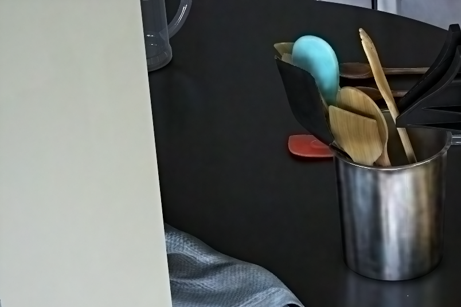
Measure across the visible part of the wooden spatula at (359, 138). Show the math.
Actual size: about 6.0 cm
Edges: (331, 129), (382, 146)
Size in pixels = sqrt((382 - 331)^2 + (146 - 129)^2) = 54 px
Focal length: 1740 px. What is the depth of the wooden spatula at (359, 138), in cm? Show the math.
Depth = focal length * actual size / size in pixels = 1740 * 6.0 / 54 = 193.3 cm
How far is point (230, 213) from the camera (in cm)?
218.5
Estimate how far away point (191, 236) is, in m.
2.112
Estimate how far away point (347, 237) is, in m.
2.038
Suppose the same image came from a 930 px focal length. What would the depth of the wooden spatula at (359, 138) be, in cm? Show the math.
Depth = focal length * actual size / size in pixels = 930 * 6.0 / 54 = 103.3 cm
